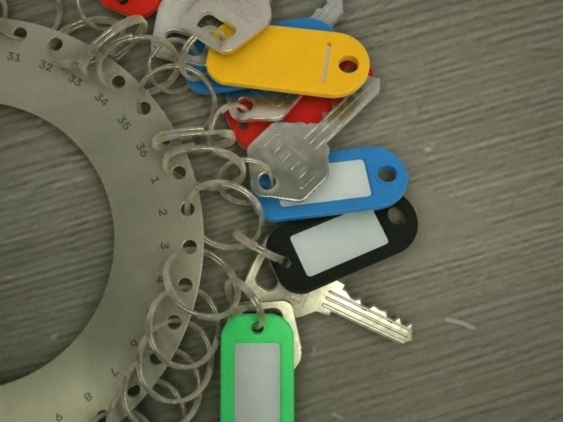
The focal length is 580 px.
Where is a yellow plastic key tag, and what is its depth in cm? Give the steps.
Location: (315, 62)
Endpoints: (208, 50), (369, 69)
Apparent size = sqrt((369 - 208)^2 + (69 - 50)^2) = 162 px
True size: about 4.9 cm
Depth = focal length * true size / apparent size = 580 * 4.9 / 162 = 17.5 cm
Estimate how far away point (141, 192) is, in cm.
17.8
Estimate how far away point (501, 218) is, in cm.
19.1
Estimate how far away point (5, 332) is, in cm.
18.3
